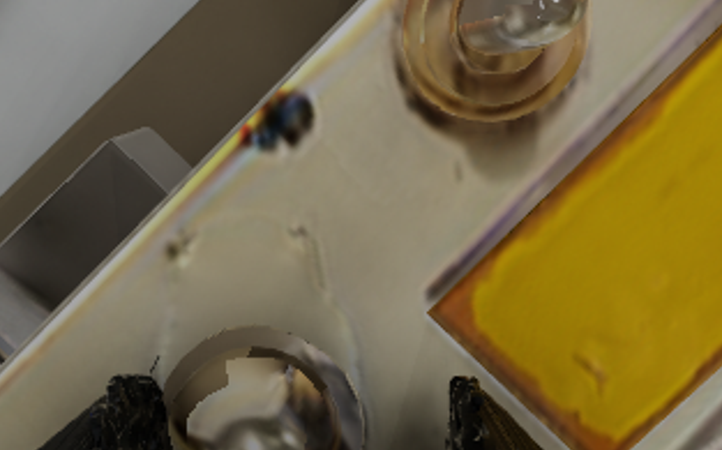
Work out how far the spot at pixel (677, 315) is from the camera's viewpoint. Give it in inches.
4.1 inches
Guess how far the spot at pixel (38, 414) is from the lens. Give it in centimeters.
9.9 centimeters
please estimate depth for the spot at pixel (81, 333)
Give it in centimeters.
9.7 centimeters
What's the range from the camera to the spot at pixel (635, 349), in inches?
4.1 inches
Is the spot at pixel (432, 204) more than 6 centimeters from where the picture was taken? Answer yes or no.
Yes
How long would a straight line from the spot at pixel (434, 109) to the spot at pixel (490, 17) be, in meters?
0.022 meters
